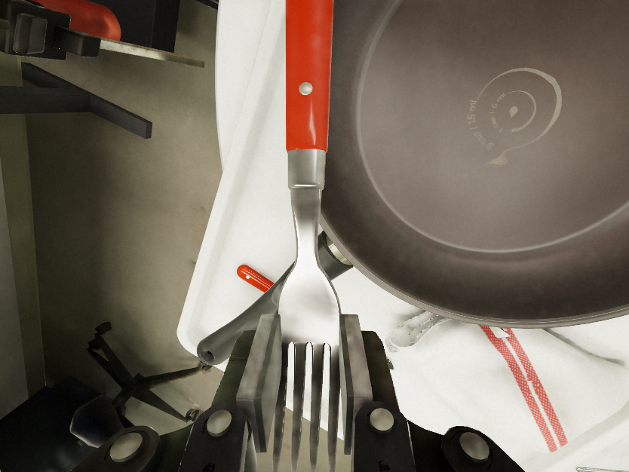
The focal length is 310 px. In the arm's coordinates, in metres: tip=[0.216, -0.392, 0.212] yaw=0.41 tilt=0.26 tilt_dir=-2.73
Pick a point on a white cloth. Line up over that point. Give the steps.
White cloth: pixel (504, 377)
Where the gripper would land: (372, 200)
Error right in the image ~ 0.132 m
Error up in the image ~ -0.143 m
Image right, in the arm's axes = (cos(yaw), sin(yaw)) = (cos(0.41), sin(0.41)) = (0.917, 0.399)
Image up, in the arm's axes = (-sin(yaw), cos(yaw)) = (-0.399, 0.917)
Move = error right * image right + error up * image up = 0.132 * (0.917, 0.399) + (-0.143) * (-0.399, 0.917) = (0.178, -0.078) m
Goal = tip + move = (0.216, -0.392) + (0.178, -0.078) = (0.394, -0.470) m
Length of the move = sqrt(0.178**2 + (-0.078)**2) = 0.194 m
Lined up before moving (within 0.02 m)? 0.194 >= 0.02, so no
